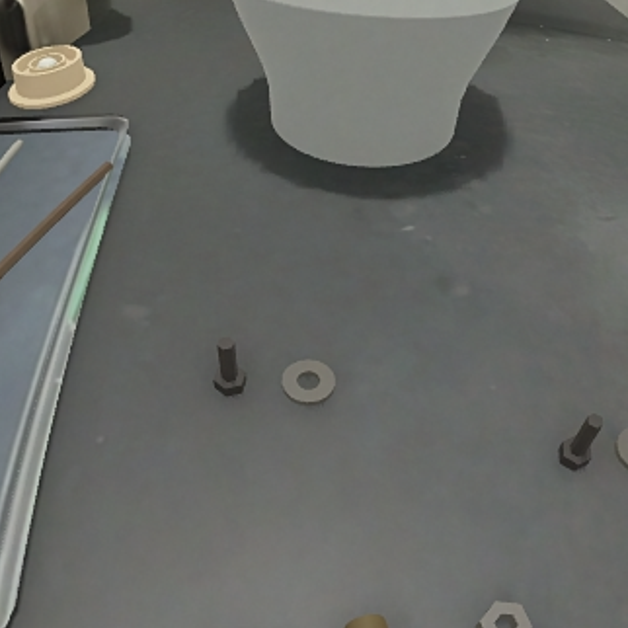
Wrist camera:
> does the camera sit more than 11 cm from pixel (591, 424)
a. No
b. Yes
b.
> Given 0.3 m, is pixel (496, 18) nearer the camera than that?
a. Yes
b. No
a.
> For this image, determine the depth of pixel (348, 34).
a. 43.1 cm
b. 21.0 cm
b.
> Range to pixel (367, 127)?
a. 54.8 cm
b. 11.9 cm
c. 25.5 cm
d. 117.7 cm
c.
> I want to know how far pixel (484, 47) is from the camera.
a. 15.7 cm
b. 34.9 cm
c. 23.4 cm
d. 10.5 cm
c.
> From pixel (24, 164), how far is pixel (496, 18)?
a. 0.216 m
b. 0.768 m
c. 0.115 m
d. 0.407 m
a.
